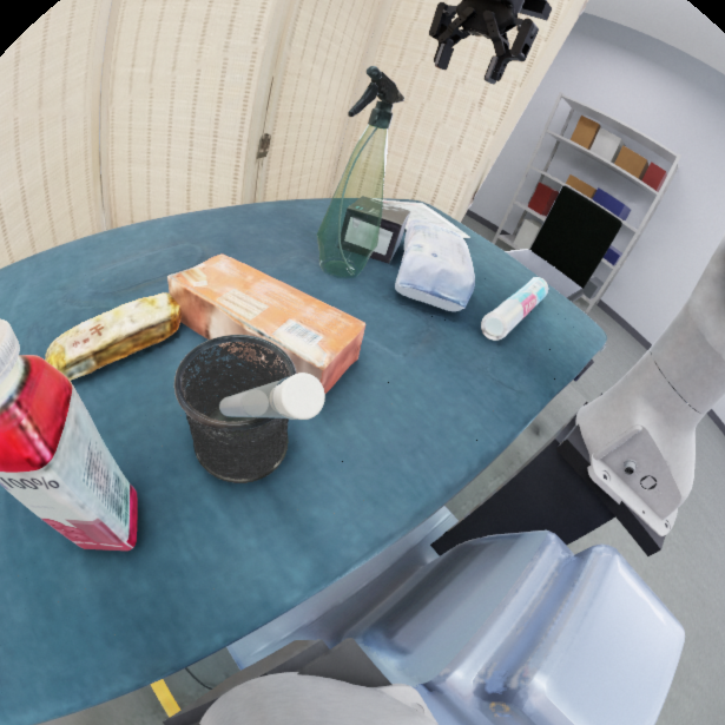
Assess if the black pen holder seen at (243, 461) is at a larger distance from the camera than the red white bottle seen at (44, 439). Return a boolean.
Answer:
True
Compute the depth of the clear white tube seen at (256, 396) in camera coordinates. I need it in cm.
Answer:
17.3 cm
Who's farther from the camera here, the spot at pixel (373, 303) or the spot at pixel (294, 513)?
Answer:
The spot at pixel (373, 303)
